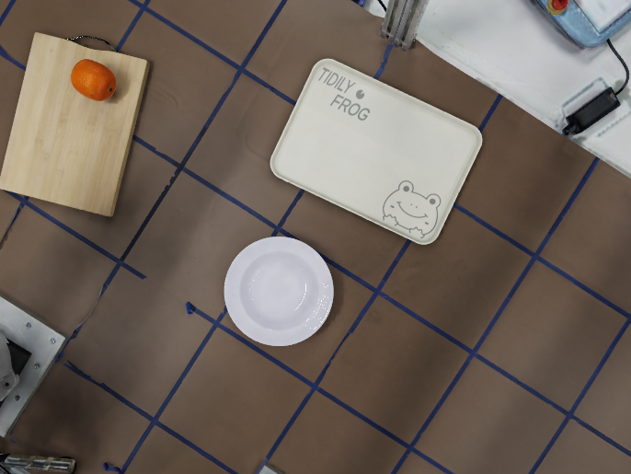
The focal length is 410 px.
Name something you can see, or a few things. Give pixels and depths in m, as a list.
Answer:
- orange (88, 72): 0.781 m
- wooden cutting board (46, 133): 0.859 m
- small adapter (582, 121): 0.880 m
- cream tray (388, 131): 0.840 m
- white round plate (272, 291): 0.856 m

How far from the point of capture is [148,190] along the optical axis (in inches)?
34.24

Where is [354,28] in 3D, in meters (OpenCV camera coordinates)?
(0.081, -0.431, 0.845)

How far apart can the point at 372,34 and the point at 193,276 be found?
62.8cm

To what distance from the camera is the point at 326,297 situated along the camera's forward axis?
821 millimetres

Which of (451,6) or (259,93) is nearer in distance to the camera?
(259,93)

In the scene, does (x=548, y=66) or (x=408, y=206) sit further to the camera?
(x=548, y=66)

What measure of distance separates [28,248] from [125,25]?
511 mm

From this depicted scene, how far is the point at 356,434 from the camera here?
85.8cm

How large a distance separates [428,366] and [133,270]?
2.136ft

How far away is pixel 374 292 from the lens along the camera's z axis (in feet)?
2.794

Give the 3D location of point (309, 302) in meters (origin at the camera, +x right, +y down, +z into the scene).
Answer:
(-0.012, 0.135, 0.845)

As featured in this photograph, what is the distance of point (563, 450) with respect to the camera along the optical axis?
2.754ft

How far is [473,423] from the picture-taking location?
33.34 inches

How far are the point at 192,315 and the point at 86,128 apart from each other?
17.38 inches

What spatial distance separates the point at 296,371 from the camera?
862 millimetres

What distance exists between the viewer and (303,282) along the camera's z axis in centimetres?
85.3
